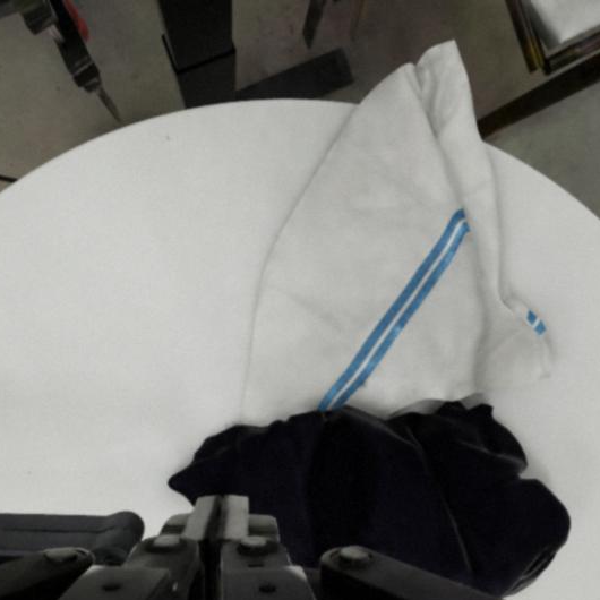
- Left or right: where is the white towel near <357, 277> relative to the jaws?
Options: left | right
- right
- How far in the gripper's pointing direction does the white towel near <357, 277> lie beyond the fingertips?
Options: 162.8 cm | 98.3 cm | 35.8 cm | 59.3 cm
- 35.8 cm
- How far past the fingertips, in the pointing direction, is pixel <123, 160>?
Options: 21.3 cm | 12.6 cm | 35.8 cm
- 35.8 cm
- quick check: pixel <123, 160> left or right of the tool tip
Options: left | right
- left
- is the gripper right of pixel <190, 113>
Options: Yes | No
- Yes
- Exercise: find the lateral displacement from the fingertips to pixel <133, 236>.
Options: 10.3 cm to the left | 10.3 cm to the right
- 10.3 cm to the left
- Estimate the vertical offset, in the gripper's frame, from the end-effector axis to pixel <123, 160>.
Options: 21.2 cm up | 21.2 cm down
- 21.2 cm up
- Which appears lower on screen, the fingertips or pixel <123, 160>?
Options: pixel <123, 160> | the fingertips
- the fingertips
